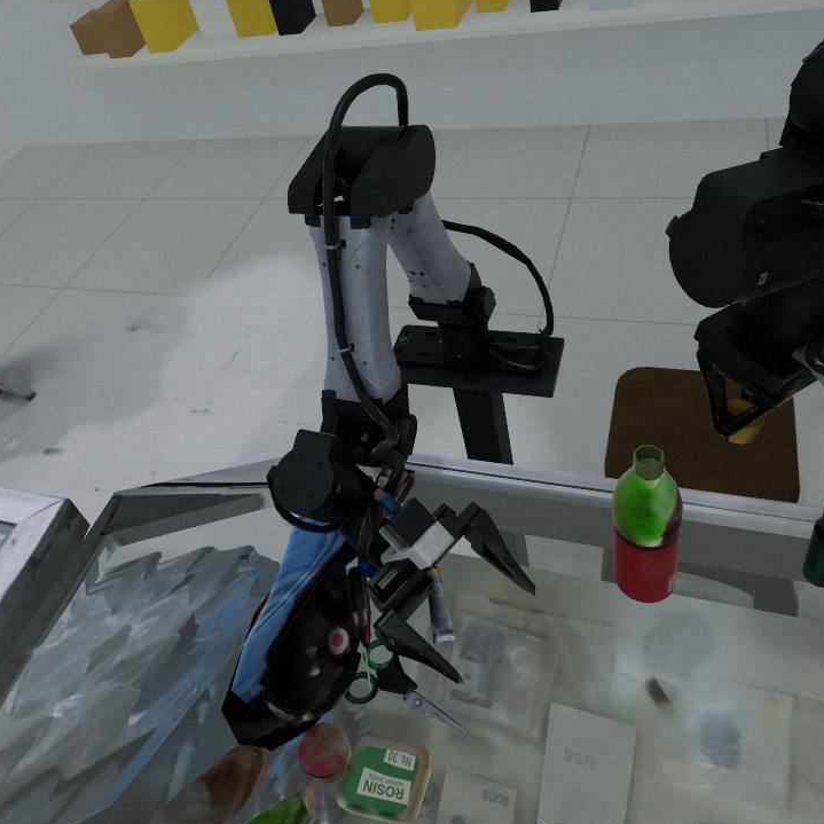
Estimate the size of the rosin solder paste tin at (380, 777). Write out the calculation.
Physical span ≈ 6.8 cm
Edge pixels: (346, 769), (425, 789)
Span in the image = √((425 - 346)² + (789 - 769)²) = 81 px
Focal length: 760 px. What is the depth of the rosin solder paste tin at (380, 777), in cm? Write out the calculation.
Distance from the camera = focal length × physical span / span in the image = 760 × 6.8 / 81 = 63.8 cm
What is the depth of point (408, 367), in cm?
101.6
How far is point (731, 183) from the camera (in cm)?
40.2
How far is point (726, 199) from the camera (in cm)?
40.0
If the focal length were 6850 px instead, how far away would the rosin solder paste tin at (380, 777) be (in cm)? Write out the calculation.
Distance from the camera = focal length × physical span / span in the image = 6850 × 6.8 / 81 = 575.1 cm
